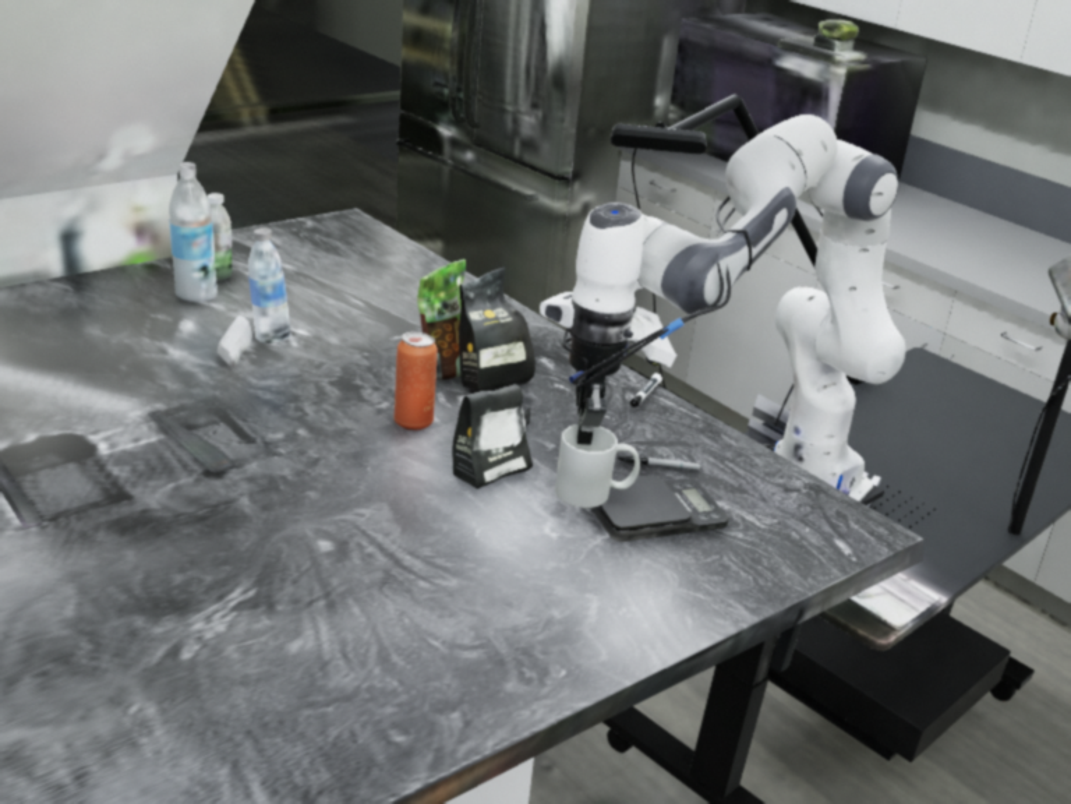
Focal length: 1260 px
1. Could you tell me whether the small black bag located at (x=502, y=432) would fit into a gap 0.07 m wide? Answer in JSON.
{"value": false}
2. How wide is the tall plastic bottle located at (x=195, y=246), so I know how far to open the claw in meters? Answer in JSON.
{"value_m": 0.08}
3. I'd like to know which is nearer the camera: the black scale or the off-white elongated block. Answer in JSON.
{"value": "black scale"}
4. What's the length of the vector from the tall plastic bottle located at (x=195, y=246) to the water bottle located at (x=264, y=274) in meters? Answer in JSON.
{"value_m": 0.22}
